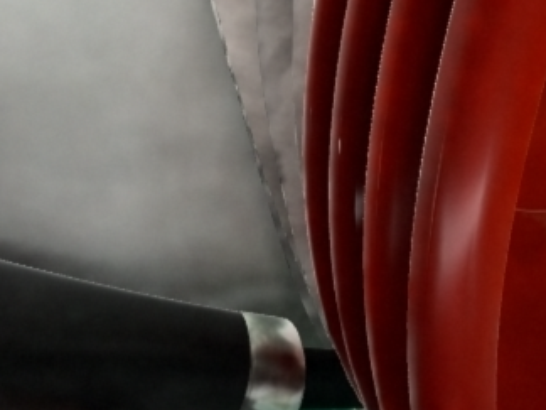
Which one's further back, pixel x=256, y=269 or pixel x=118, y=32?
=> Looks like pixel x=256, y=269.
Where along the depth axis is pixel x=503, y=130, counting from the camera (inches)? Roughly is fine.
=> That's 1 inch.
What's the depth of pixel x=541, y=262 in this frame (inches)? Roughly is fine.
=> It's 4 inches away.
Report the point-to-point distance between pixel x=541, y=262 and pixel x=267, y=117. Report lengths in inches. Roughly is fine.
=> My estimate is 3 inches.
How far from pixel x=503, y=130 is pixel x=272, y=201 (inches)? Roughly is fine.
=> It comes to 4 inches.
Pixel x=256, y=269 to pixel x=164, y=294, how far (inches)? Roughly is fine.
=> Just about 1 inch.
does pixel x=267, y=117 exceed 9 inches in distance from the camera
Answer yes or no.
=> No
